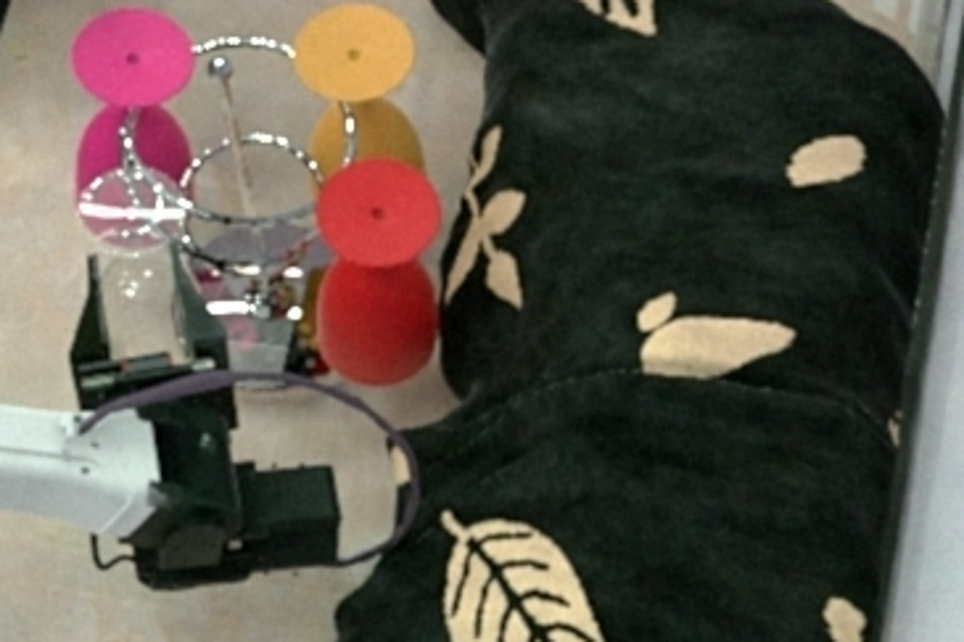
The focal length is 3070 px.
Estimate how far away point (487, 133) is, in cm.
210.9
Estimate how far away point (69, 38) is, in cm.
230.1
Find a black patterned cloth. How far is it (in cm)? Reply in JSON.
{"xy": [664, 318], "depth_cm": 196.8}
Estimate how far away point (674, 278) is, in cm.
199.3
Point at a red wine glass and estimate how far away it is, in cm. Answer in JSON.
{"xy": [394, 323], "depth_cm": 202.2}
